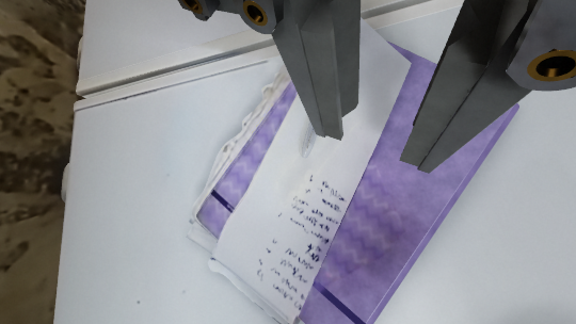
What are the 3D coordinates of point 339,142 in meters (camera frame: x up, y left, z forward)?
(0.016, -0.041, 0.183)

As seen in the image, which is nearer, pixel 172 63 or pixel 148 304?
pixel 148 304

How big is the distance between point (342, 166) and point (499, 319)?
147 millimetres

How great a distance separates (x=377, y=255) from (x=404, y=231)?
0.025 m

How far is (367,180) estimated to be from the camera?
17.3 centimetres

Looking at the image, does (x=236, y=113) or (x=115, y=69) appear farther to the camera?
(x=115, y=69)

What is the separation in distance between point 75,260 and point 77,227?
0.108 ft

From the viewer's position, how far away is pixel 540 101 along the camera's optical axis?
16.7cm

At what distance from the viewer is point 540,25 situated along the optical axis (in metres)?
0.028

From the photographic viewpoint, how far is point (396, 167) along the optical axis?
16.8cm

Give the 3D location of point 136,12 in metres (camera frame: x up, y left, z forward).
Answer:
(0.191, 0.190, 0.314)

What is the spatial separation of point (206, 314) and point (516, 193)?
26.6cm

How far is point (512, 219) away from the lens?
6.37 inches

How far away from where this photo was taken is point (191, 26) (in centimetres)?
28.3

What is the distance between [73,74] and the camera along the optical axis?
14.98 inches

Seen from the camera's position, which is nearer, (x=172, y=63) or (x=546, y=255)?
(x=546, y=255)

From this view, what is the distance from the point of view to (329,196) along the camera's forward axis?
0.585 feet
